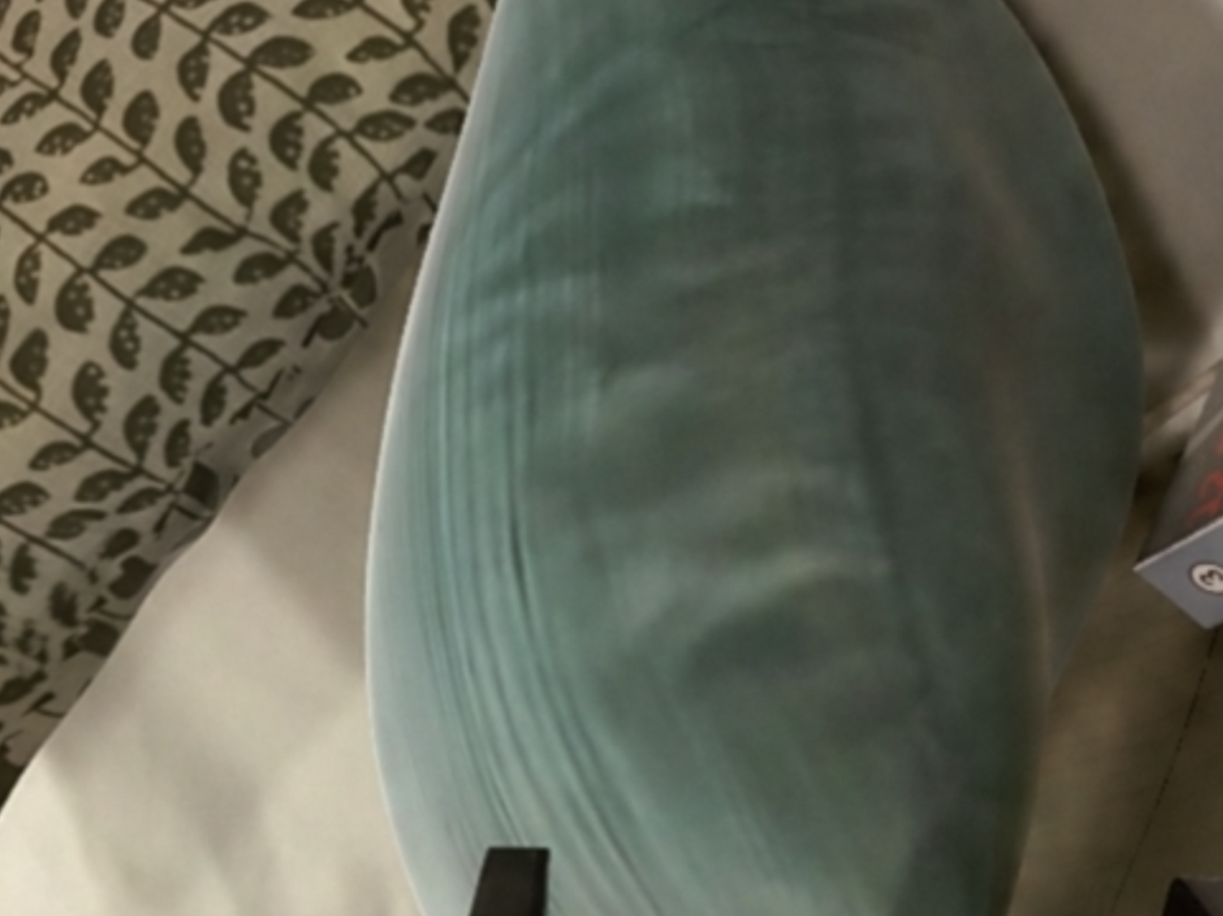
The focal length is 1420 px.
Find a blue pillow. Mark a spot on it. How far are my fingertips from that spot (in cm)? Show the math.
Where the fingertips would meet: at (849, 912), depth ≈ 16.7 cm
Blue pillow: at (870, 413), depth ≈ 20.6 cm
Ahead = object depth - fingertip depth = 20.6 - 16.7 = 3.9 cm
Right of the fingertips ≈ 1.1 cm
Down from the fingertips ≈ -6.6 cm
Straight-line distance = √(ahead² + right² + down²) = √(3.9² + 1.1² + (-6.6)²) = 7.7 cm
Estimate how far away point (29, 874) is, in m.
0.625
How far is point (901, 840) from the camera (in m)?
0.170
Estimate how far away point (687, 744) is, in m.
0.204
